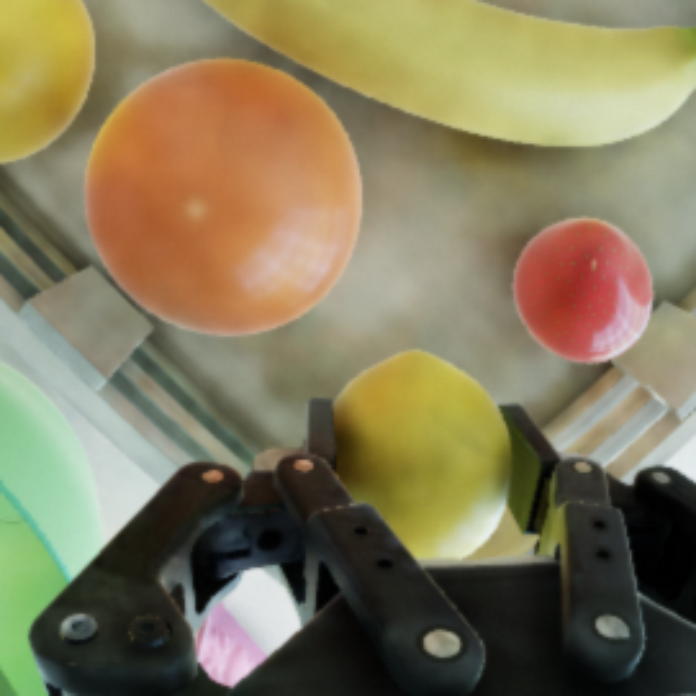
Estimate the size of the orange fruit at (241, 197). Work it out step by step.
Physical size ≈ 6.3 cm
Opposite edges: (84, 197), (361, 197)
Apparent size = 361 - 84 = 277 px
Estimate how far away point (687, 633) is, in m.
0.071
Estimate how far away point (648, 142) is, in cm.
17.2
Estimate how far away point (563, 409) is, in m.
0.202
